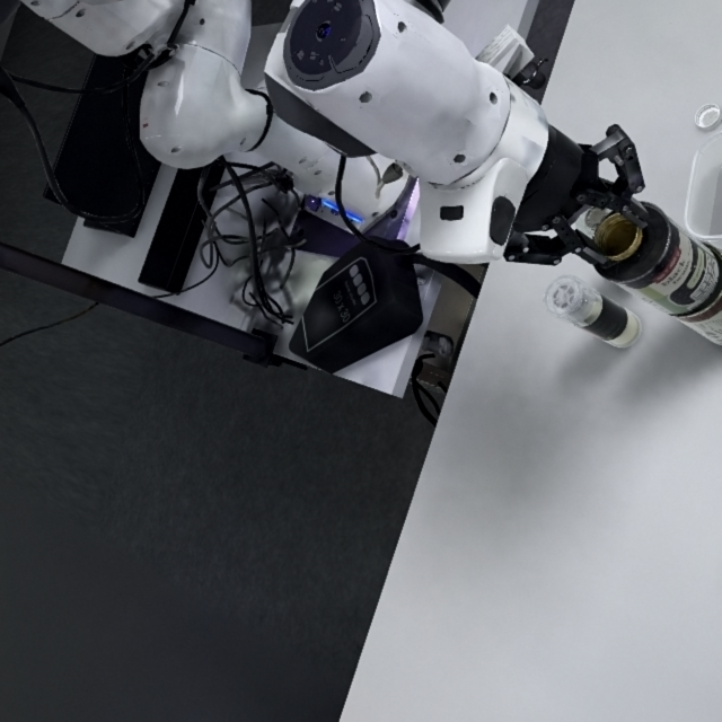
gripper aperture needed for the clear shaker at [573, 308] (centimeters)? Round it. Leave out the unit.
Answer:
4
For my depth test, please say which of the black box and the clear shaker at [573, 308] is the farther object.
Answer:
black box
